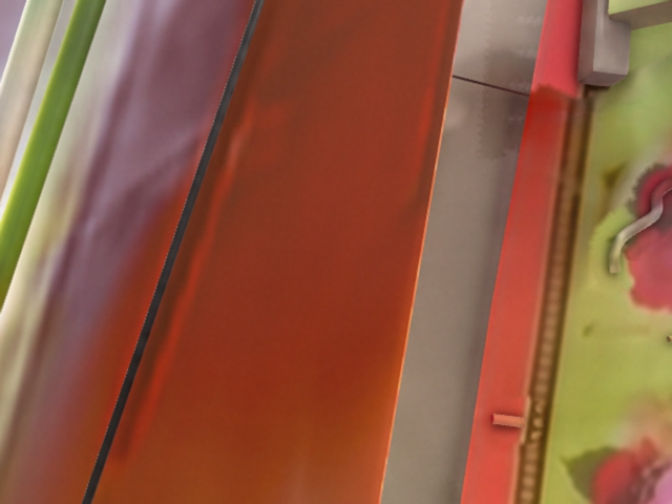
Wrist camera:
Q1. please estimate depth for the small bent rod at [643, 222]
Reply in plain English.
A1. About 35.6 centimeters.

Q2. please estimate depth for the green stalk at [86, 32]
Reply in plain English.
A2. About 11.9 centimeters.

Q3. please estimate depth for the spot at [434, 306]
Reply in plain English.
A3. About 35.3 centimeters.

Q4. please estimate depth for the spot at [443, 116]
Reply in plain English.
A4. About 13.1 centimeters.

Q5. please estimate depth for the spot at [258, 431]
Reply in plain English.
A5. About 12.3 centimeters.

